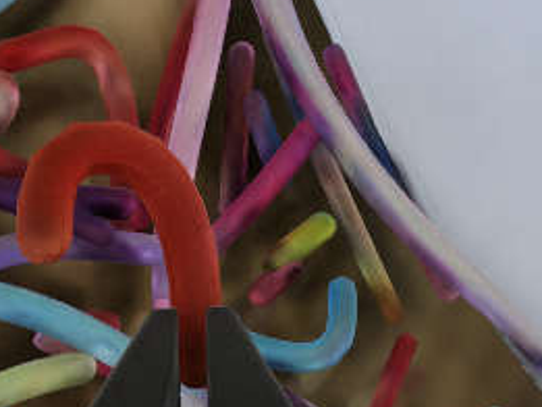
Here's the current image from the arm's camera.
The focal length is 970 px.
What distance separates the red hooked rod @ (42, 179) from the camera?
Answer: 10.6 cm
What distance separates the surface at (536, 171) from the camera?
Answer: 22.7 cm
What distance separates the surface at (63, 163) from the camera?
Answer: 10.6 cm
